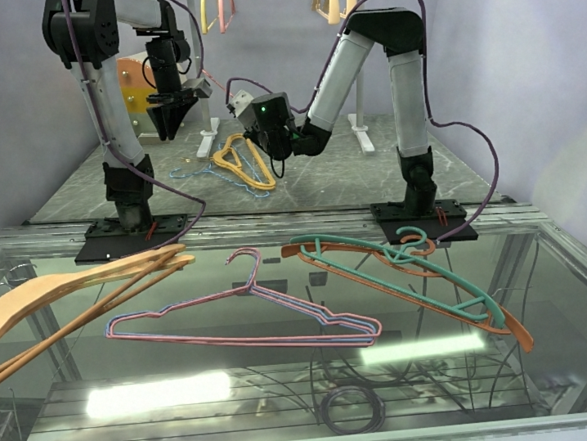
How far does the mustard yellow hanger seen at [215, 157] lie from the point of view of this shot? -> 111.4 cm.
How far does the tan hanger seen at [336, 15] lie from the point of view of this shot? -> 95.7 cm.
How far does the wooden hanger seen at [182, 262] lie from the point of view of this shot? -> 71.0 cm.
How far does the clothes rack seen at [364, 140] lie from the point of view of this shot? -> 122.5 cm.
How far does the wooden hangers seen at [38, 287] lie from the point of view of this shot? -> 63.0 cm.
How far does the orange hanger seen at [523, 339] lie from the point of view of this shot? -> 55.8 cm.
